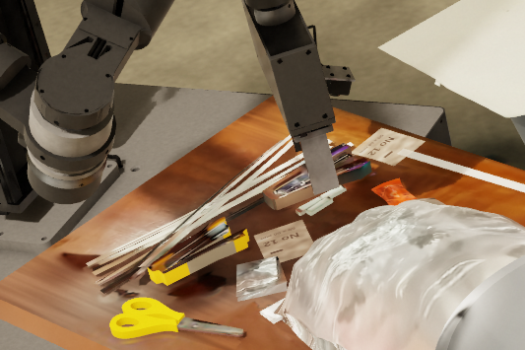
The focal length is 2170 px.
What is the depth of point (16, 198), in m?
2.437
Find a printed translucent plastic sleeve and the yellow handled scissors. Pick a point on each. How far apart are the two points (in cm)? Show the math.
Printed translucent plastic sleeve: pixel (290, 245), depth ≈ 208.2 cm
Yellow handled scissors: pixel (154, 320), depth ≈ 201.4 cm
Gap across the image ≈ 14.2 cm
Depth gap = 208.2 - 201.4 = 6.8 cm
Straight-line distance = √(gap across the image² + depth gap²) = √(14.2² + 6.8²) = 15.7 cm
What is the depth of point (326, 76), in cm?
202.4
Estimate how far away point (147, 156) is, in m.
2.575
